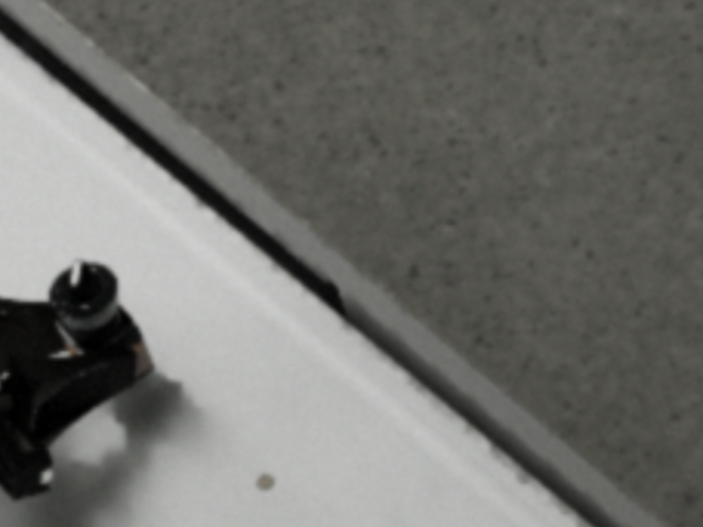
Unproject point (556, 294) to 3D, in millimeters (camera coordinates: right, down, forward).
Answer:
(93, 14, 2745)

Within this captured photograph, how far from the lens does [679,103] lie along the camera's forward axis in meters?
2.801

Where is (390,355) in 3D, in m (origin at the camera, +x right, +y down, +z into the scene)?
(0.018, 0.044, 2.916)

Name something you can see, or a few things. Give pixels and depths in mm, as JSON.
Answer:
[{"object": "black rotary knob switch", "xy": [81, 325], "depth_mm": 2828}]

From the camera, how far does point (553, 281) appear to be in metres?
2.750

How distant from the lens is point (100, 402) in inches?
112.14

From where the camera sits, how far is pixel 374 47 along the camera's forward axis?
286.3cm

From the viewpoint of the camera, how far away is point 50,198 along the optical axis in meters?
2.976

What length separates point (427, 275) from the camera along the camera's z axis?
276.8cm

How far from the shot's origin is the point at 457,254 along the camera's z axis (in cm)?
277.2

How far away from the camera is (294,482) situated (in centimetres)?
283.1
